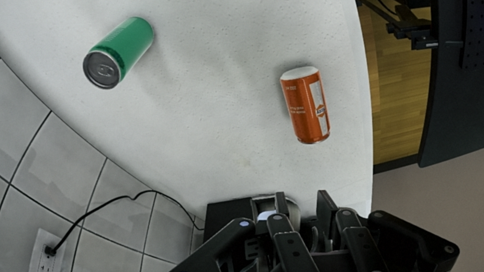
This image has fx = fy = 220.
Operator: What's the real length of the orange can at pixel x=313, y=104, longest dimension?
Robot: About 0.115 meters
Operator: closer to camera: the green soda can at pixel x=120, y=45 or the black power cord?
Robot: The green soda can
